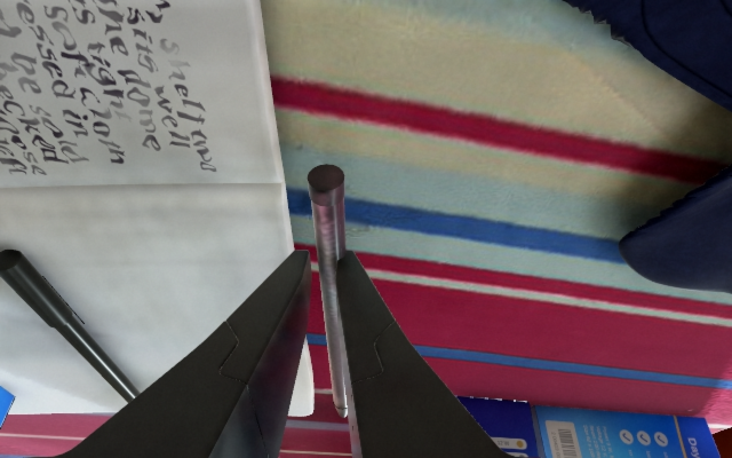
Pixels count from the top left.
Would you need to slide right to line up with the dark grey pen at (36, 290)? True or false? false
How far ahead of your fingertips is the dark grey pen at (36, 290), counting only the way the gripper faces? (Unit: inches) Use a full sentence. Along where the gripper points, the separation between its tips and the dark grey pen at (36, 290) is 0.7 in.
